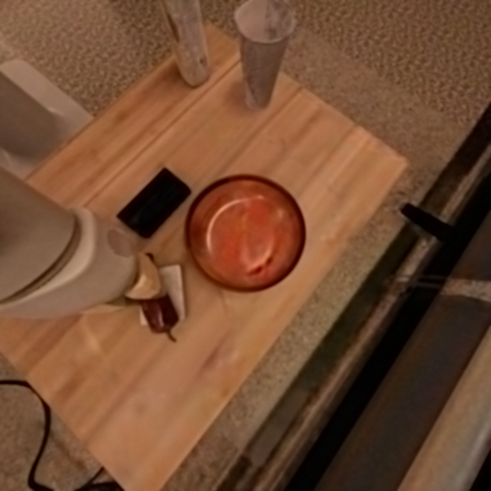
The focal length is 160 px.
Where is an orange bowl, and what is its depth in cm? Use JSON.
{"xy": [239, 210], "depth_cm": 31.6}
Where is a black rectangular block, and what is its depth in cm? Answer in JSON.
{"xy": [173, 189], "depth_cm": 30.2}
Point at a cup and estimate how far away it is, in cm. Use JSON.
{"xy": [270, 21], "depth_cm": 27.5}
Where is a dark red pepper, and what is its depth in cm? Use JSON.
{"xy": [154, 315], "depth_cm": 23.0}
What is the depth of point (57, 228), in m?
0.106
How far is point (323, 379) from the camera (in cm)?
69.3
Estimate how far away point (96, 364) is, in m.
0.280
